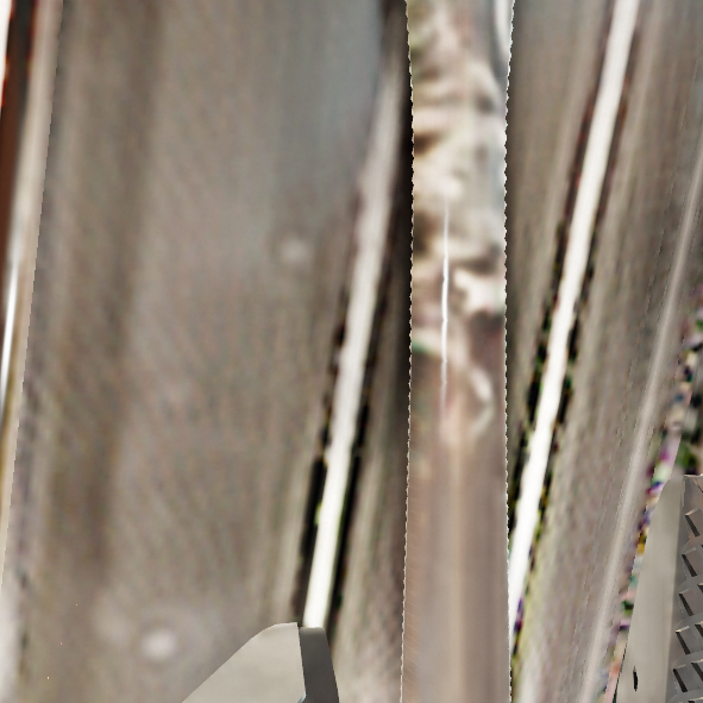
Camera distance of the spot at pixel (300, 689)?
That's 65 mm.
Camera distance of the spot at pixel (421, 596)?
That's 96 mm.
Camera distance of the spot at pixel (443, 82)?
That's 84 mm.
